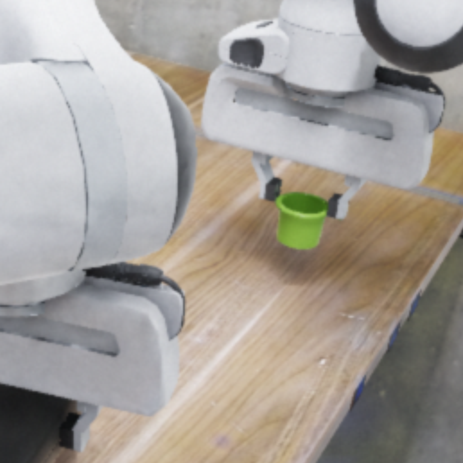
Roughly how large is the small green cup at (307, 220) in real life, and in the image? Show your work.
Actual size ≈ 4.1 cm
Opposite edges: (278, 220), (324, 220)
Size in pixels = 324 - 278 = 46 px
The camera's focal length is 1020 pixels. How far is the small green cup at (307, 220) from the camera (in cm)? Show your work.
Distance = focal length × actual size / size in pixels = 1020 × 4.1 / 46 = 90.9 cm
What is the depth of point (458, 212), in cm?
113.2
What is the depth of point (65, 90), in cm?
43.3
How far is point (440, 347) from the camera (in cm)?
150.5
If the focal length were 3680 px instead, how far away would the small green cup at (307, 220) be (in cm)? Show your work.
Distance = focal length × actual size / size in pixels = 3680 × 4.1 / 46 = 328.0 cm
